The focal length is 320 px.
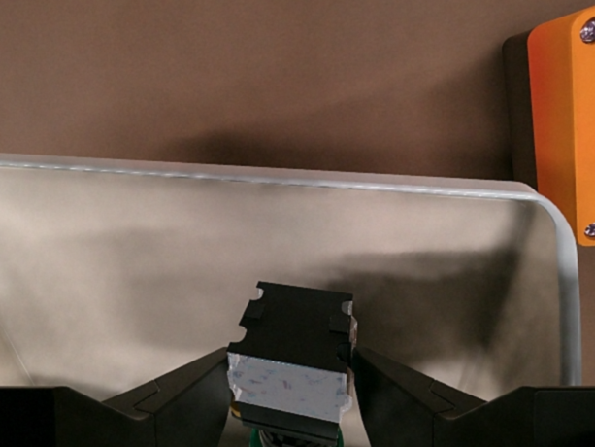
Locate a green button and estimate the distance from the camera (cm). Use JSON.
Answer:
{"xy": [293, 409], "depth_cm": 9.3}

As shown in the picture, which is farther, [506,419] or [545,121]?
[545,121]

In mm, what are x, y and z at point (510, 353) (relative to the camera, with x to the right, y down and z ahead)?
(67, 41, 100)

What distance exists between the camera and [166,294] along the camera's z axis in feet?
0.477

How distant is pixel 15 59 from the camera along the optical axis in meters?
0.218

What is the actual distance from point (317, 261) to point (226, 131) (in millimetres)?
121

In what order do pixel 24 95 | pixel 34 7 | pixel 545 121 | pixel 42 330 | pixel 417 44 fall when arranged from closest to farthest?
pixel 545 121 → pixel 417 44 → pixel 42 330 → pixel 34 7 → pixel 24 95

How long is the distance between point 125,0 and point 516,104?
8.58 inches

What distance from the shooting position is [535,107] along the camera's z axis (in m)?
0.126

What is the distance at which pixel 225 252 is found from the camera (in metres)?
0.128

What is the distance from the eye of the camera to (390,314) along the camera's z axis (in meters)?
0.124

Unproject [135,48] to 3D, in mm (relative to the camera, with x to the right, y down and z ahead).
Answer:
(-100, -108, 194)

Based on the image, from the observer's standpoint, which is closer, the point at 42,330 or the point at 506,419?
the point at 506,419

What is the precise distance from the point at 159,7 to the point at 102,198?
0.410 feet

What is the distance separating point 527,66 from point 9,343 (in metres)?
0.303

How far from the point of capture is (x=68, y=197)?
5.25 inches

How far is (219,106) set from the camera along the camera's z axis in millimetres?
196

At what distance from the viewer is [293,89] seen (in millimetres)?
181
